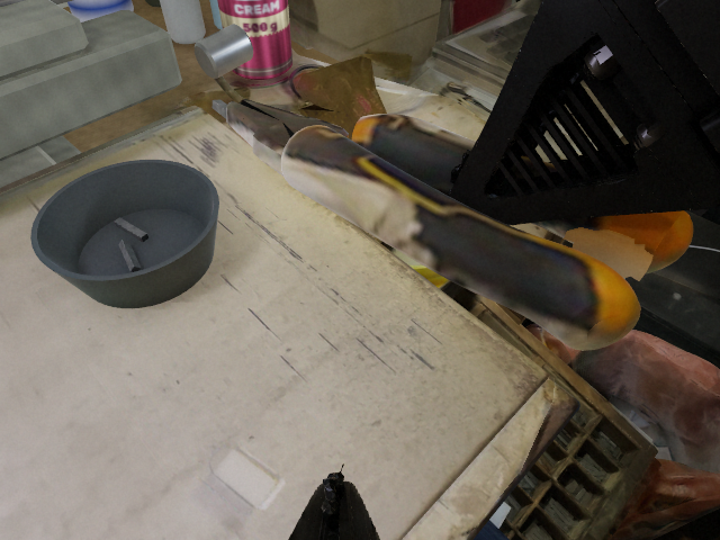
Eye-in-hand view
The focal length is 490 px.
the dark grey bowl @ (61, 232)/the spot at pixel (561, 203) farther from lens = dark grey bowl @ (61, 232)
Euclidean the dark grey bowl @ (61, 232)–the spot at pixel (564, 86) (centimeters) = 24.9
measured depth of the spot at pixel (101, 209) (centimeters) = 28.1
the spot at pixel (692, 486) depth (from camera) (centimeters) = 57.0
